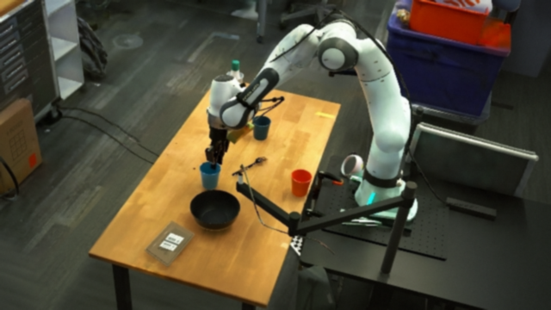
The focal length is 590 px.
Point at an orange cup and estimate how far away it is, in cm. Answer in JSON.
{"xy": [297, 189], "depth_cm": 216.3}
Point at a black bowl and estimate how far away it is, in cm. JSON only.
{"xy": [217, 206], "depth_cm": 210.2}
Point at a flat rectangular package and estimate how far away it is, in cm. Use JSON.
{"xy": [164, 244], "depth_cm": 192.6}
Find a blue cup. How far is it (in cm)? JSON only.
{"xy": [208, 182], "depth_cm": 215.4}
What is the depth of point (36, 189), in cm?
317.7
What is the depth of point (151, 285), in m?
2.739
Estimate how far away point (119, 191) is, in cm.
321.8
